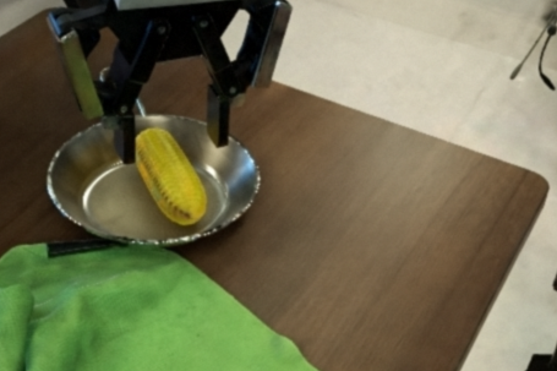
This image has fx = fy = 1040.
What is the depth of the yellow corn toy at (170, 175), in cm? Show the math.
Physical size ~ 3.1 cm
Opposite edges: (149, 188), (190, 164)
Size in pixels = sqrt((190 - 149)**2 + (188 - 164)**2) = 48 px
Distance = focal length * physical size / size in pixels = 1040 * 3.1 / 48 = 67.2 cm
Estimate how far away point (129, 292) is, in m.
0.60
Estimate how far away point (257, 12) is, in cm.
62.1
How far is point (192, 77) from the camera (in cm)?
82.3
